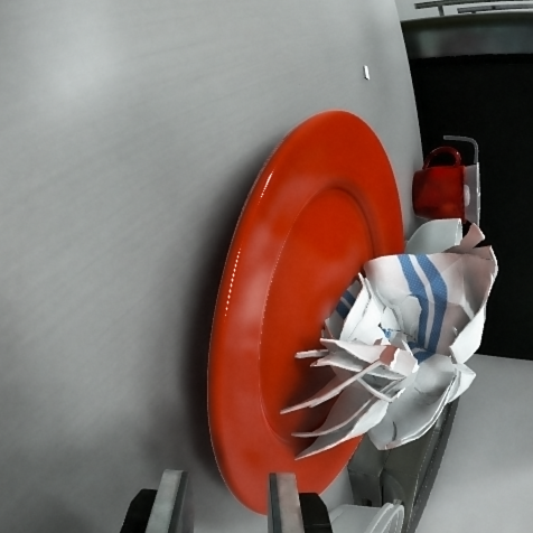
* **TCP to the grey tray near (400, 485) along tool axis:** 231 millimetres
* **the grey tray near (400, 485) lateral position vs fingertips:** Right 184 millimetres
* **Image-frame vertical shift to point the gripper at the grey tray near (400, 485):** Down
